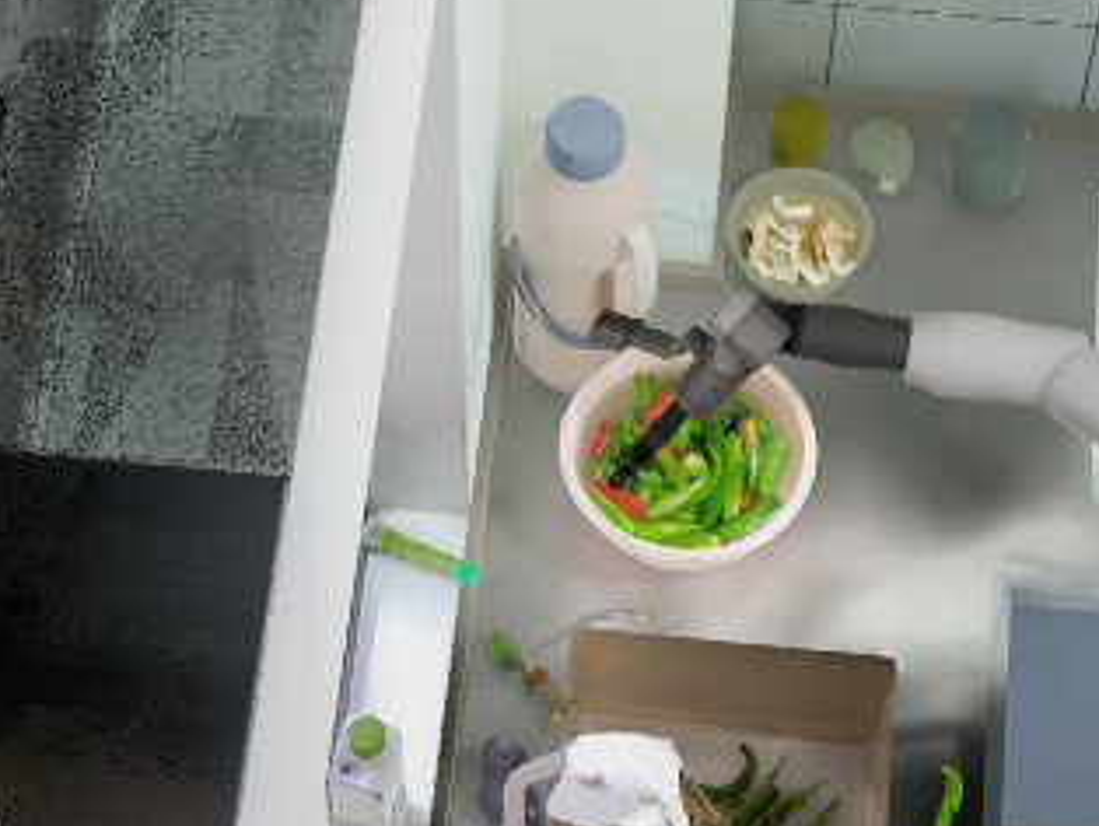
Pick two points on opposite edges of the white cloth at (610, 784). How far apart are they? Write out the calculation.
Physical size ≈ 12.9 cm
Edges: (560, 777), (685, 795)
Apparent size = √((685 - 560)² + (795 - 777)²) = 126 px
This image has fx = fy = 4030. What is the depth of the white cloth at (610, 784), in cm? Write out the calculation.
Depth = focal length · physical size / apparent size = 4030 · 12.9 / 126 = 412.6 cm
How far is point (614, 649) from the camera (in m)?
4.482
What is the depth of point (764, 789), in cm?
453.5
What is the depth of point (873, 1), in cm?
462.0
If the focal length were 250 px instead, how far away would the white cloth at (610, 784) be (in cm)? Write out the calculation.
Depth = focal length · physical size / apparent size = 250 · 12.9 / 126 = 25.6 cm
